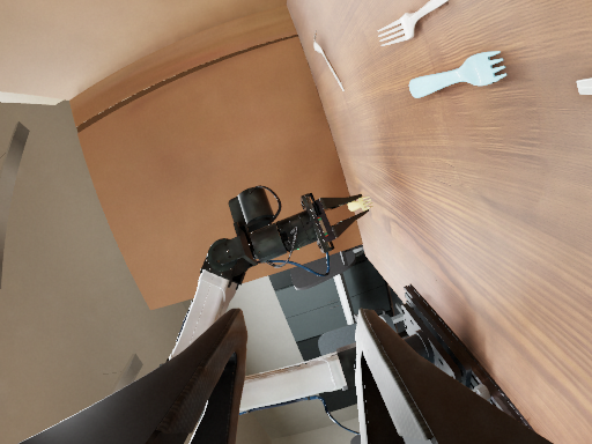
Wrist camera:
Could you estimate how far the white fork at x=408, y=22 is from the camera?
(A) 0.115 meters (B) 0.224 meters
B
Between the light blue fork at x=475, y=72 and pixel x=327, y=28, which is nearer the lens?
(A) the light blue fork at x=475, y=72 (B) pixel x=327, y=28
A
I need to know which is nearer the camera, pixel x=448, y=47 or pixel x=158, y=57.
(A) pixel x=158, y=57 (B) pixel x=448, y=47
B
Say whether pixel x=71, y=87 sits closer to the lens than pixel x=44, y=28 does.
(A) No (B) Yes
A
